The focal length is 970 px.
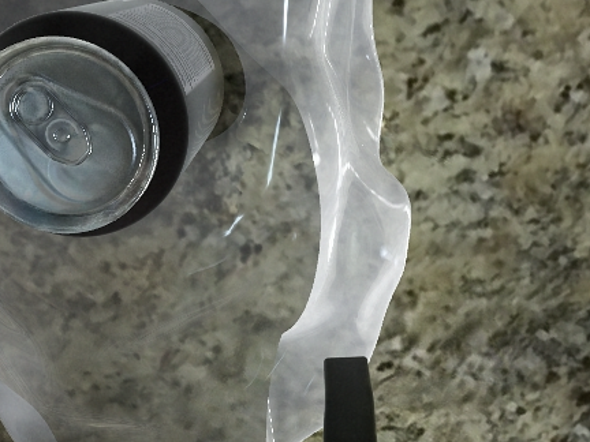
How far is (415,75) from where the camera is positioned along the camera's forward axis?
38.0 cm

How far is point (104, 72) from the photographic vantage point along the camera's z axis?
26.5cm

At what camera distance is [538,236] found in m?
0.396

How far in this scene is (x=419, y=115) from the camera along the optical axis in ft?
1.261

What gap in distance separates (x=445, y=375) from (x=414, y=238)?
63 millimetres

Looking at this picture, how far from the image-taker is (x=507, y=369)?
0.411 metres

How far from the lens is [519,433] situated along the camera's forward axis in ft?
1.375

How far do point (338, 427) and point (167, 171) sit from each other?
15.4 cm

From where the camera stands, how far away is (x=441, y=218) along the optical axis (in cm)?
39.5

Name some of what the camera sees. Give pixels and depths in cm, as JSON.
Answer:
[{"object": "beverage can", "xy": [120, 97], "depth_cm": 26.6}]

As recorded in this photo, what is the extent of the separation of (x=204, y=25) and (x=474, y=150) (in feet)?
0.386

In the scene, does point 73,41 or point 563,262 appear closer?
point 73,41

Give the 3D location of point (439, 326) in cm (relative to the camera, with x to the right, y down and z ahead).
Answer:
(6.0, 4.4, 40.8)

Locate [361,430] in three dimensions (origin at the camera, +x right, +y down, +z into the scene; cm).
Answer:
(0.9, 2.9, 13.5)

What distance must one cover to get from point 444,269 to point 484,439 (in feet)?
0.262

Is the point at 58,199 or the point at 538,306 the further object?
the point at 538,306

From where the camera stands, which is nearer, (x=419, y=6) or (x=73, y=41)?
(x=73, y=41)

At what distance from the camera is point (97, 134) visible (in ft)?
0.884
